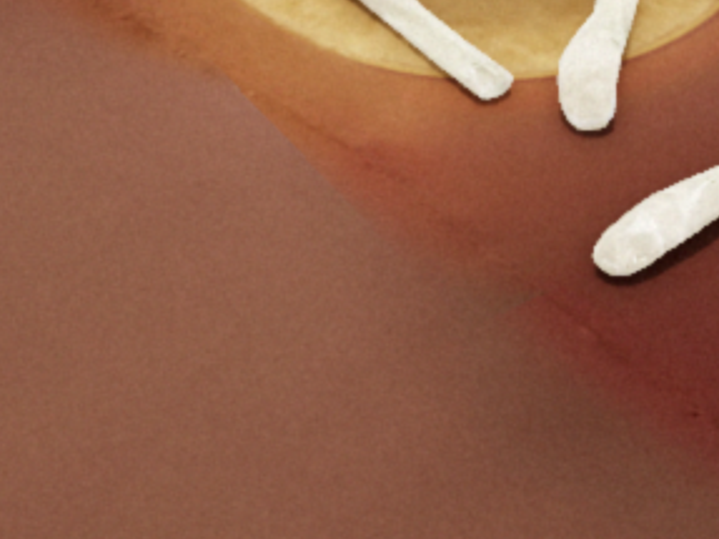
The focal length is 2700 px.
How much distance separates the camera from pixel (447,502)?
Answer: 1.29 m
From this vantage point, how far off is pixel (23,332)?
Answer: 1.37 m
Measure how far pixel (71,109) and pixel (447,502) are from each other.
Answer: 0.35 m
